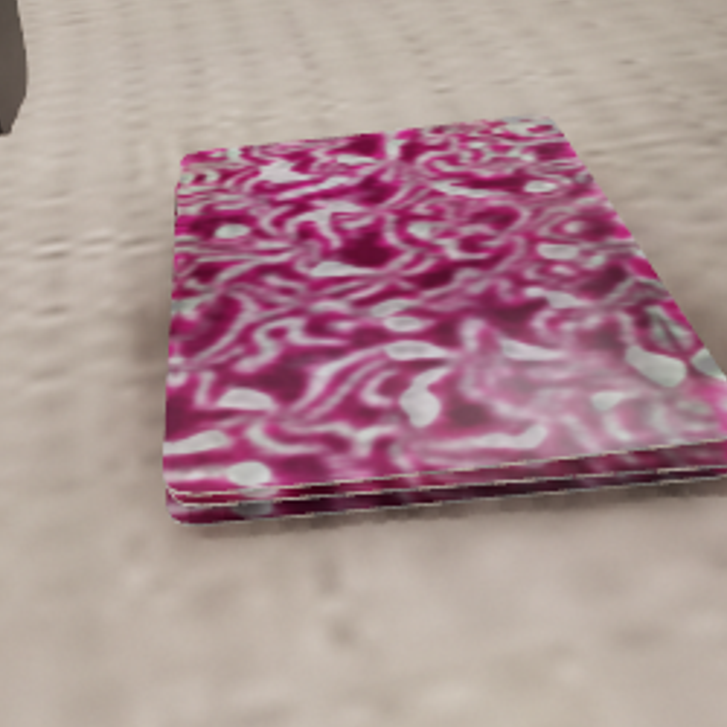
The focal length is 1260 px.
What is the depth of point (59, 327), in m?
0.166
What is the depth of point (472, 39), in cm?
25.3
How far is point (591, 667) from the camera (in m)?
0.106
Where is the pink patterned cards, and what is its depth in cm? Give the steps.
Position in the image: (440, 344)
Edges: (169, 328), (656, 275)
Size in pixels = sqrt((656 - 169)**2 + (328 - 275)**2) = 490 px
Physical size ~ 5.8 cm
Distance = focal length * physical size / size in pixels = 1260 * 5.8 / 490 = 14.9 cm
